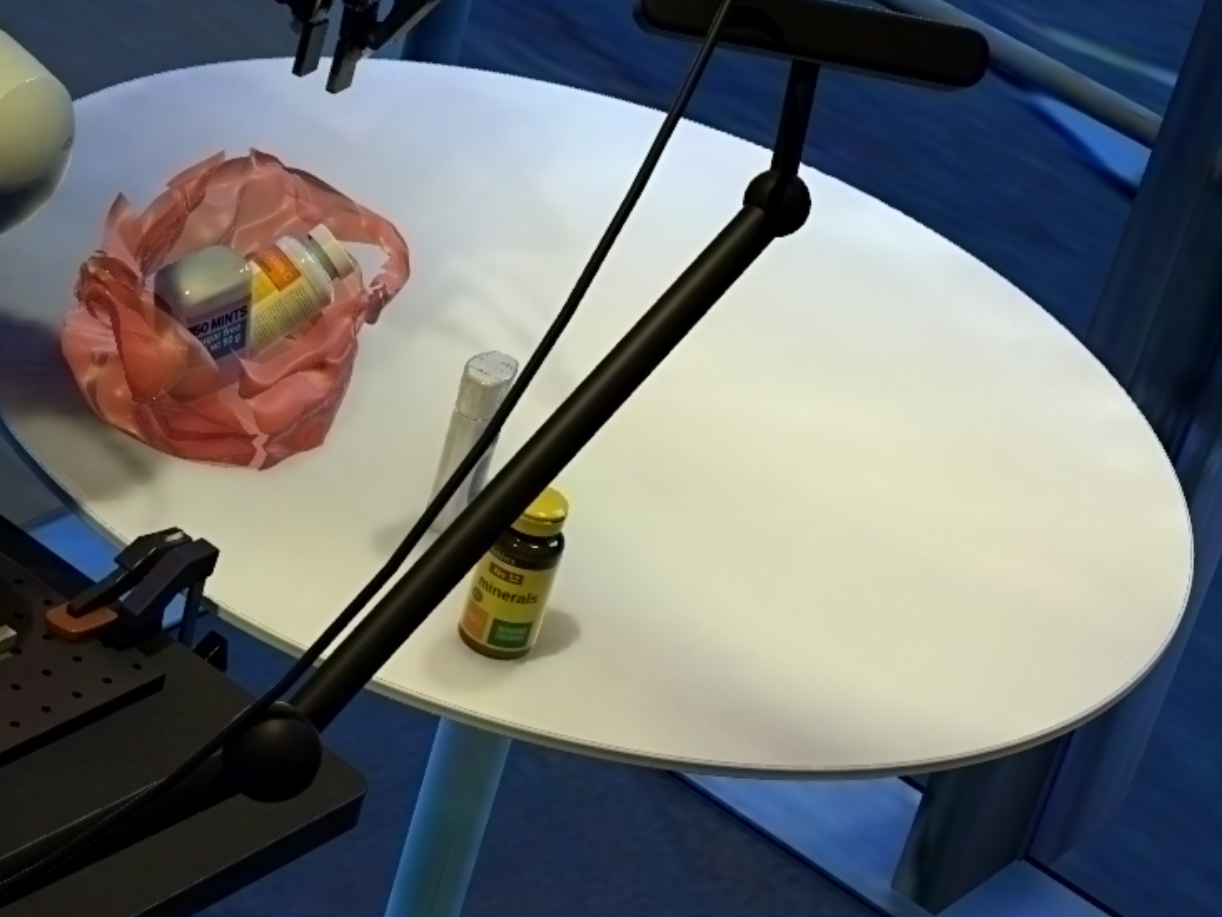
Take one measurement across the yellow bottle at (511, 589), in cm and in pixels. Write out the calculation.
True span ≈ 5.0 cm
Edges: (470, 577), (547, 601)
Apparent span = √((547 − 470)² + (601 − 577)²) = 81 px
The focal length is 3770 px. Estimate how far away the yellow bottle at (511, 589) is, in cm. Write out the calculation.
Depth = focal length × true span ÷ apparent span = 3770 × 5.0 ÷ 81 = 232.7 cm
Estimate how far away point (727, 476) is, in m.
2.60
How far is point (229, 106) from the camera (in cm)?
288.0
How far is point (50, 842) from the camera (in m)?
1.78
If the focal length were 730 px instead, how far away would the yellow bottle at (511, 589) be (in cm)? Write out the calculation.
Depth = focal length × true span ÷ apparent span = 730 × 5.0 ÷ 81 = 45.1 cm
